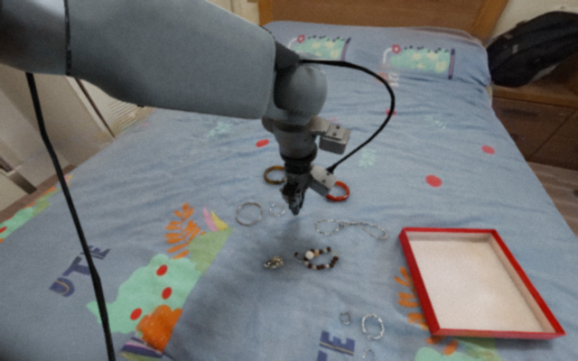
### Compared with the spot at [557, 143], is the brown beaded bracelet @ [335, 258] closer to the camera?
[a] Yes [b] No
a

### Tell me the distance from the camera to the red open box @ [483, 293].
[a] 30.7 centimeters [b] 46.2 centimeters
b

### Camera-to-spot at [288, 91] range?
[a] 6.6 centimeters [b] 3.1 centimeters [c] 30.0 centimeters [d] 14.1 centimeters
c

